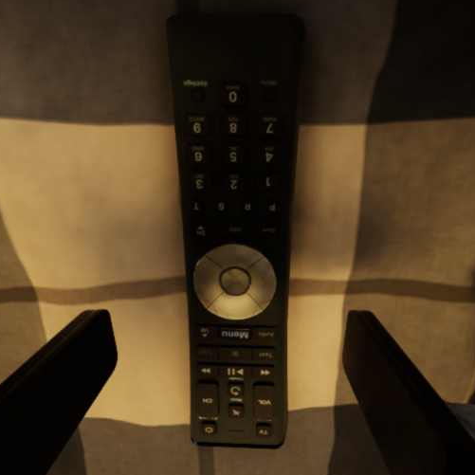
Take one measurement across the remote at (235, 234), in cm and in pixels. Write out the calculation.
Actual size ≈ 18.2 cm
Opposite edges: (235, 13), (235, 447)
Apparent size = 447 - 13 = 434 px
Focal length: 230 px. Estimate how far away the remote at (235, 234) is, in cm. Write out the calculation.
Depth = focal length * actual size / apparent size = 230 * 18.2 / 434 = 9.6 cm
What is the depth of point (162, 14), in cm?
9.1
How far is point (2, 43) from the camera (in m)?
0.09
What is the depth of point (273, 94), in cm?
7.9
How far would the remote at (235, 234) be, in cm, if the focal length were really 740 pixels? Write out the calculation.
Depth = focal length * actual size / apparent size = 740 * 18.2 / 434 = 31.0 cm
